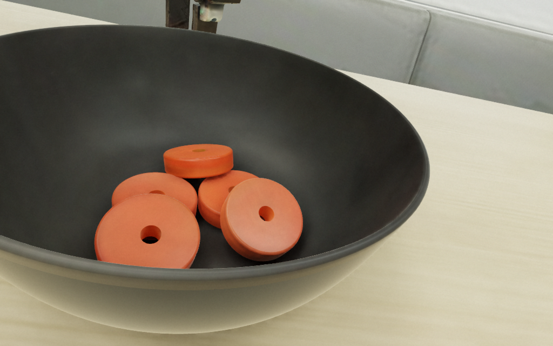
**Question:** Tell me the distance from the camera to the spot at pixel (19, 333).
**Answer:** I'd say 102 millimeters.

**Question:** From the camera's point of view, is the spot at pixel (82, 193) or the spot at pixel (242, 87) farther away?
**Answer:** That's the spot at pixel (242, 87).

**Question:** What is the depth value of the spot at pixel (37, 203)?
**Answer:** Looks like 128 millimeters.

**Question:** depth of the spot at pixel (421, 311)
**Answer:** The camera is 139 millimeters from the spot at pixel (421, 311).

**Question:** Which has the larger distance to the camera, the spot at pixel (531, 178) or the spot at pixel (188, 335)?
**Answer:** the spot at pixel (531, 178)

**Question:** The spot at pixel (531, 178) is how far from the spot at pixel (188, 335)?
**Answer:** That's roughly 301 millimeters.

